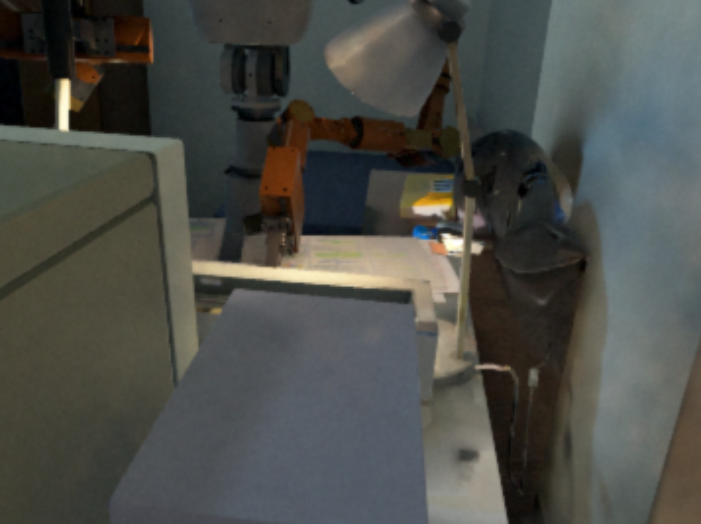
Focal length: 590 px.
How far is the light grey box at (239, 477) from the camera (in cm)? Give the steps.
True size ≈ 14.4 cm
Endpoints: (121, 477), (426, 477)
Size in pixels = 426 − 121 = 305 px
Distance from the camera = focal length × true size ÷ size in pixels = 590 × 14.4 ÷ 305 = 27.9 cm
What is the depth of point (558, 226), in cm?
135.8
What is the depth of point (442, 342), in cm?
69.6
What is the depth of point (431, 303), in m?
0.565
